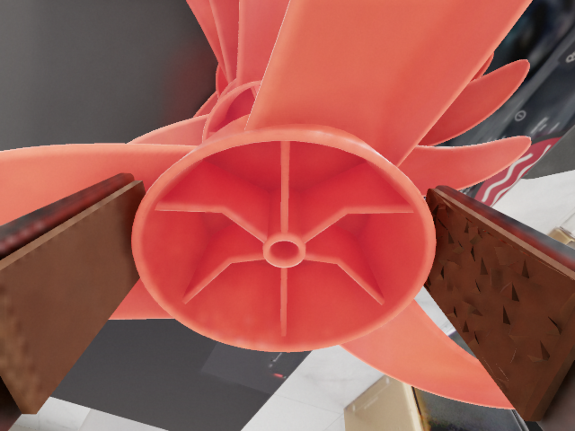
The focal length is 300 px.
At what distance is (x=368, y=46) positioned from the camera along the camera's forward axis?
62 mm

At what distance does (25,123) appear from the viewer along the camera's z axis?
29.3cm

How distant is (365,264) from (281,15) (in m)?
0.129

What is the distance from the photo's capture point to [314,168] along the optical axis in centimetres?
9.9

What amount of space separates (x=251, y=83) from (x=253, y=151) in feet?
0.245

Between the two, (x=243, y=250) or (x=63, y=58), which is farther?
(x=63, y=58)

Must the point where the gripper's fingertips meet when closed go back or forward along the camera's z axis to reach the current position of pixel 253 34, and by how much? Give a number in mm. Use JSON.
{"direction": "forward", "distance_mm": 62}

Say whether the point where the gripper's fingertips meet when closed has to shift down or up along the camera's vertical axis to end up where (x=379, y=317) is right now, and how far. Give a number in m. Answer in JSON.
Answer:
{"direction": "down", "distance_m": 0.029}

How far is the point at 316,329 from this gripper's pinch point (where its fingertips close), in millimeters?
42

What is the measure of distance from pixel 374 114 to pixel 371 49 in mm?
16

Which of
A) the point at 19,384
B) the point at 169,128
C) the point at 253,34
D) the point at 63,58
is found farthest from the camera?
the point at 63,58

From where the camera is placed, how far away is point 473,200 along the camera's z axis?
7.1 centimetres

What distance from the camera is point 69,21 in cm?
24.7

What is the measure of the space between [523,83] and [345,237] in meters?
0.299

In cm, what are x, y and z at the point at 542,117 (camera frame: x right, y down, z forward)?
(25.6, -9.9, 30.6)

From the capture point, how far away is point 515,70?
226 millimetres

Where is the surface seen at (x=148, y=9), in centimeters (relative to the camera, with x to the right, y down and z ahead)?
(-11.1, -16.6, 24.5)

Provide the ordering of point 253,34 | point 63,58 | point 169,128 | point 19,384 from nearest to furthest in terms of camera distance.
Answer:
point 19,384, point 253,34, point 169,128, point 63,58

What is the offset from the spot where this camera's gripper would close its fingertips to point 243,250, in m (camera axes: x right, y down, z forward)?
(-0.013, 0.008, 0.009)

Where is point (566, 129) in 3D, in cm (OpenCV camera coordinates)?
(28.9, -8.9, 31.6)

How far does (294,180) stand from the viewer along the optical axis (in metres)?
0.101

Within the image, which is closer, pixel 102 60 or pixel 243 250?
pixel 243 250

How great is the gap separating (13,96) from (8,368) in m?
0.345

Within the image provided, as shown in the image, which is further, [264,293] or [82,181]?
[264,293]

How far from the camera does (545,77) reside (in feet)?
0.933

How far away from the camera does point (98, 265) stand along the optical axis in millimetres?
61

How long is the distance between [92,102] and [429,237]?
0.321 metres
